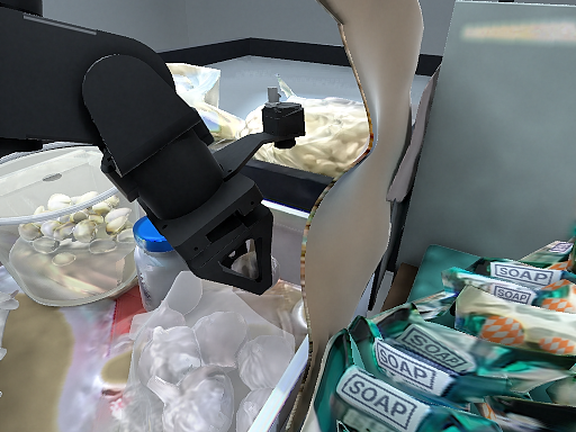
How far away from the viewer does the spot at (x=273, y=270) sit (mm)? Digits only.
311
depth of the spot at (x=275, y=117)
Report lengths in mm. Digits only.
277
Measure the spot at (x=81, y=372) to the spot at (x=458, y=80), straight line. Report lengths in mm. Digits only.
414
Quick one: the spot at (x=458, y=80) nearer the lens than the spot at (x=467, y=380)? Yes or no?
no
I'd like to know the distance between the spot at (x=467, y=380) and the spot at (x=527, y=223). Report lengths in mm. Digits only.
232
